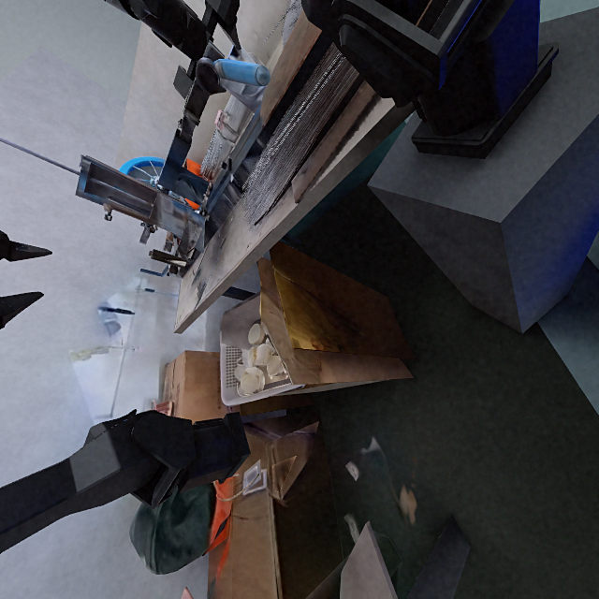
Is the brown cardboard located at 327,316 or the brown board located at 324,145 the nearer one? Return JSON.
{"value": "brown board"}
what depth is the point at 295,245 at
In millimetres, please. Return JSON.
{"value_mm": 1424}
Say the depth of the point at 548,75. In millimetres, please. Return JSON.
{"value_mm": 146}
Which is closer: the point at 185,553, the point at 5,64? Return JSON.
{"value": "point at 185,553"}
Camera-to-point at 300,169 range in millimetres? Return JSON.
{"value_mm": 344}
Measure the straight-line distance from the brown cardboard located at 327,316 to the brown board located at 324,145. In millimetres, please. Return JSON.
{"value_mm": 332}
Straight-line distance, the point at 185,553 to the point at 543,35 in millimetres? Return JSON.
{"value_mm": 999}
